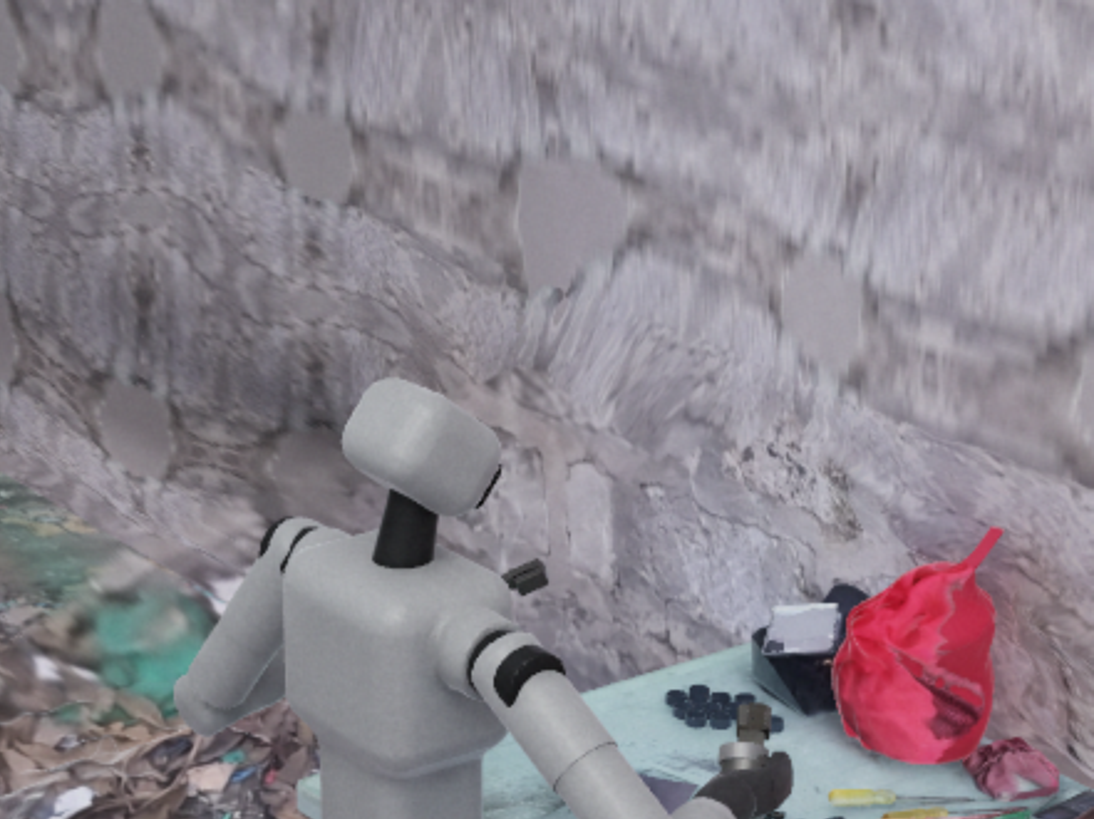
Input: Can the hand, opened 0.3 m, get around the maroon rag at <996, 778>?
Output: Yes
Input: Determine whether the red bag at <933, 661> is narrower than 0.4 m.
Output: Yes
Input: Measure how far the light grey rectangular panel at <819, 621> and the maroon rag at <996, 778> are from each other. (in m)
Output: Approximately 0.40 m
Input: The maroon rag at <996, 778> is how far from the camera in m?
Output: Approximately 4.25 m
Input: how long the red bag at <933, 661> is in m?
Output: Approximately 0.27 m
